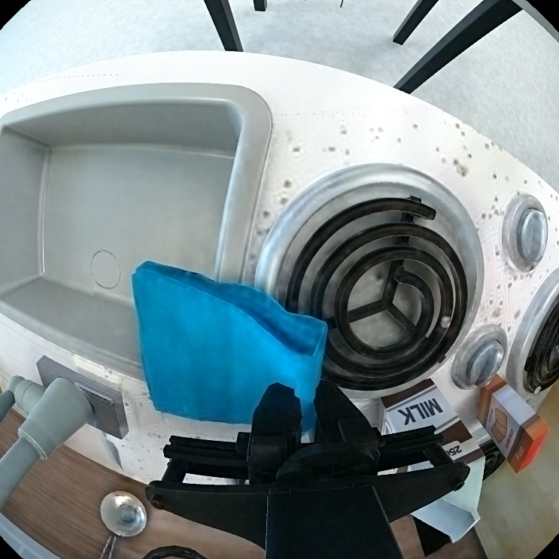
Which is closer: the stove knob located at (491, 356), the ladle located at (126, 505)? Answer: The stove knob is closer to the camera.
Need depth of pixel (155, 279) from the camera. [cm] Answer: Approximately 11.2 centimetres.
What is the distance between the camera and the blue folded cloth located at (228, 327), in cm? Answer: Around 11.5 centimetres.
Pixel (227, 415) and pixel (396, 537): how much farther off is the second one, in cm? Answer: I'd say 2.4 centimetres.
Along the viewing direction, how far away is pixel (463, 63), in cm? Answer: Roughly 52.8 centimetres from the viewpoint.
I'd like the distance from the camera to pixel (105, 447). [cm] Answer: It's 18.4 centimetres away.
